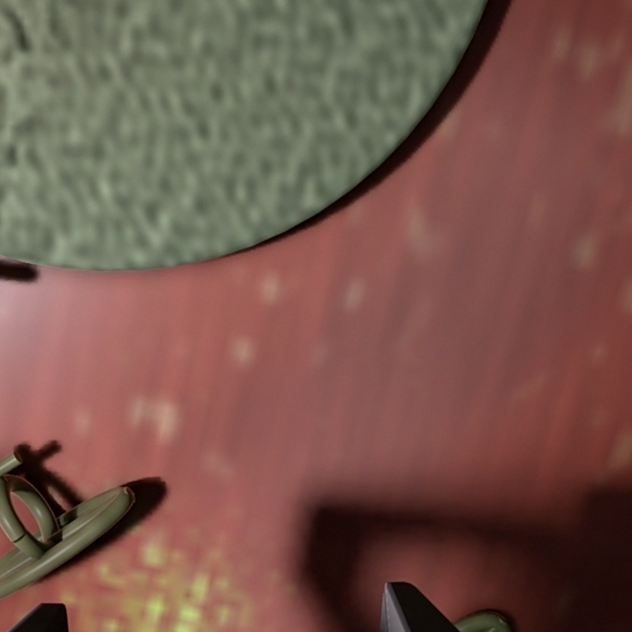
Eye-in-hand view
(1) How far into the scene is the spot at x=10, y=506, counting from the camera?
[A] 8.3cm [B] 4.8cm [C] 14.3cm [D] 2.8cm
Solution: [C] 14.3cm
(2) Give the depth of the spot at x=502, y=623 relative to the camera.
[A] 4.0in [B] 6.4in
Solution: [B] 6.4in
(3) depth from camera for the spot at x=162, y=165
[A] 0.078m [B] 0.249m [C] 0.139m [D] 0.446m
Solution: [C] 0.139m
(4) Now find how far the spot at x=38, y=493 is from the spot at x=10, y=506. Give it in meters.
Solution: 0.011m
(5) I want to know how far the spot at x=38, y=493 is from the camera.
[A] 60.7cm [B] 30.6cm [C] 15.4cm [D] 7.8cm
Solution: [C] 15.4cm
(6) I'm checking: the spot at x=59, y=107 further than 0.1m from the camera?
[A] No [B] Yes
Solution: [B] Yes
